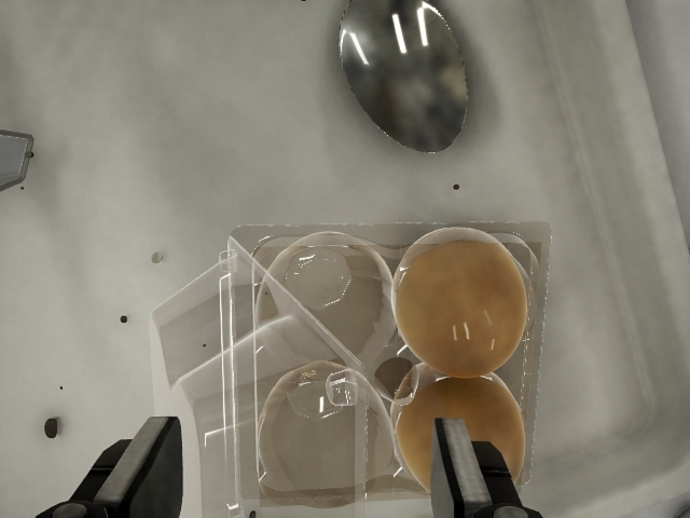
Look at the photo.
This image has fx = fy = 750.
distance camera the egg at (460, 282)
A) 0.88 m B) 0.57 m C) 0.37 m D) 0.24 m
D
How far is the point at (513, 454) from me, looking through this camera?
A) 0.40 m B) 0.65 m C) 0.25 m D) 0.15 m
C
Taking depth into account, what's the distance between the egg at (460, 282) and the point at (480, 100)?
A) 0.04 m B) 0.05 m C) 0.08 m D) 0.12 m
C
Is the point at (456, 400) or is the point at (570, 263) the farther one from the camera?
A) the point at (456, 400) B) the point at (570, 263)
B
